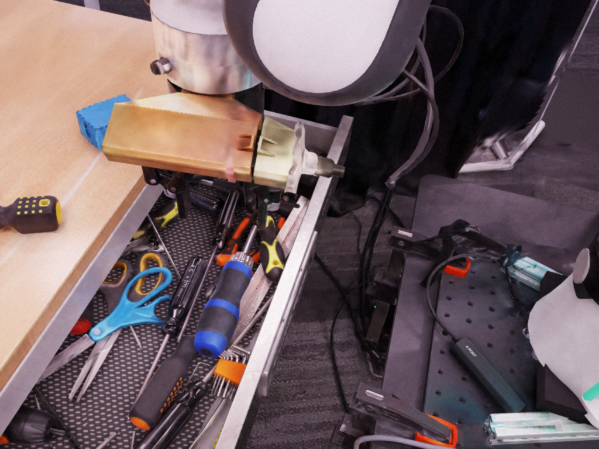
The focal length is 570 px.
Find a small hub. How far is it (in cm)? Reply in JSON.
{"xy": [470, 361], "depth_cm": 61.0}
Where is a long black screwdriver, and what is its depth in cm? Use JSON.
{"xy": [182, 299], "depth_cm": 62.7}
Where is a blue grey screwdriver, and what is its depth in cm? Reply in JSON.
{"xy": [217, 316], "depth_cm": 59.7}
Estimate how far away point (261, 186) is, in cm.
50.8
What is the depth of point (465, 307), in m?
0.67
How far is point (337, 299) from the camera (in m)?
1.61
